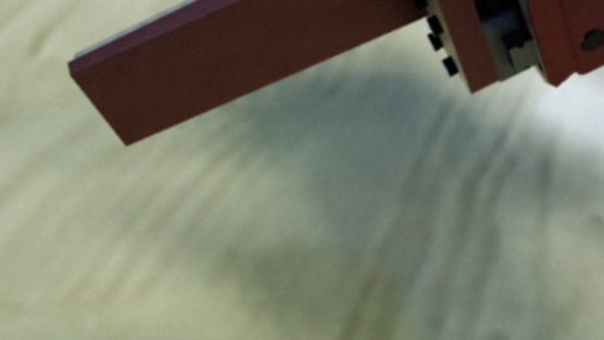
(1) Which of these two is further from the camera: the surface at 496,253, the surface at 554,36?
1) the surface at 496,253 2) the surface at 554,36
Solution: 1) the surface at 496,253
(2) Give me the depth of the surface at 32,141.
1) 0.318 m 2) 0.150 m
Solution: 1) 0.318 m
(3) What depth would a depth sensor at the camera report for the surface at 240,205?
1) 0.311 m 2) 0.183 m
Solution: 1) 0.311 m
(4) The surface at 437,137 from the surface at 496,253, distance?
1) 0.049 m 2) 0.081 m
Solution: 1) 0.049 m
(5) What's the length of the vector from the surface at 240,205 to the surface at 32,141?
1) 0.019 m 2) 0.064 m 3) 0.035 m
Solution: 2) 0.064 m
